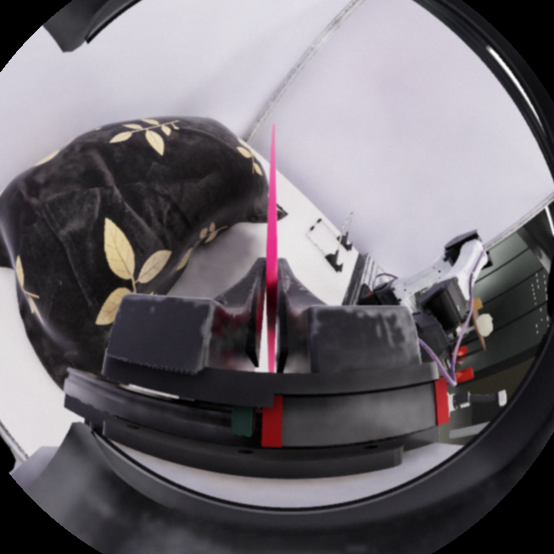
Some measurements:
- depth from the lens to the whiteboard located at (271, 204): 138 millimeters
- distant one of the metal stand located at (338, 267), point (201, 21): the metal stand located at (338, 267)
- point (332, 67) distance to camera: 558 millimeters
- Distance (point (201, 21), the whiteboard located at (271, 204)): 483 millimeters
